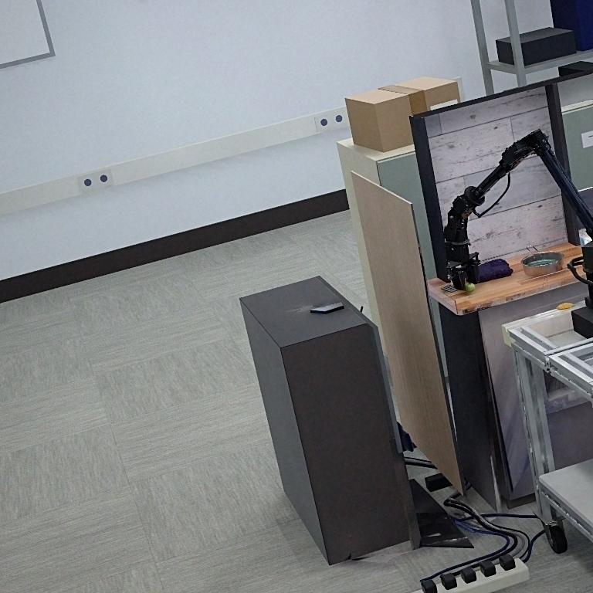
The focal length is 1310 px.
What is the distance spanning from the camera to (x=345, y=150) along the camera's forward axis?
3878mm

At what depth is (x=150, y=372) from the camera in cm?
448.7

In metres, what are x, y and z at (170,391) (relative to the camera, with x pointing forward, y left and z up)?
(4.273, 0.412, -0.309)

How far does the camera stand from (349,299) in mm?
4797

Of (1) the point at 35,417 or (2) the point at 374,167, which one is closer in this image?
(2) the point at 374,167

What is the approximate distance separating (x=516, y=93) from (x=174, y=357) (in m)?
1.971

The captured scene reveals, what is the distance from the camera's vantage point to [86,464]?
3.835m

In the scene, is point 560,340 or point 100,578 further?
point 100,578

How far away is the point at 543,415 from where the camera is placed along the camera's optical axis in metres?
2.731

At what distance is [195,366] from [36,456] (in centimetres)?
69.8

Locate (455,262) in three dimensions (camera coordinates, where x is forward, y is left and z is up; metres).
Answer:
(2.936, -0.356, 0.077)

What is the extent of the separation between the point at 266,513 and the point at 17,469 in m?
0.980

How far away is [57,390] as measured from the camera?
4512 mm

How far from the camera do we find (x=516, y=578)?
2732mm

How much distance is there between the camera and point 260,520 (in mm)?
3266

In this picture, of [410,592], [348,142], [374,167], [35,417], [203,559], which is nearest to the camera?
[410,592]

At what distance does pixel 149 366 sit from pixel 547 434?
208.3 centimetres
